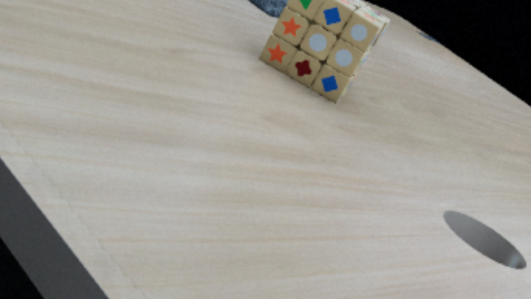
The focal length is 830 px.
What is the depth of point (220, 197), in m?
0.31
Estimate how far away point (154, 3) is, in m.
0.50
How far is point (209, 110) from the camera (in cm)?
38.4
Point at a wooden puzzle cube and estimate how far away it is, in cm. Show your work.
Position in the image: (339, 34)
Edges: (281, 12), (365, 61)
Size in pixels = √((365 − 281)² + (61 − 12)²) = 97 px
Physical size ≈ 6.1 cm
Distance = focal length × physical size / size in pixels = 830 × 6.1 / 97 = 52.2 cm
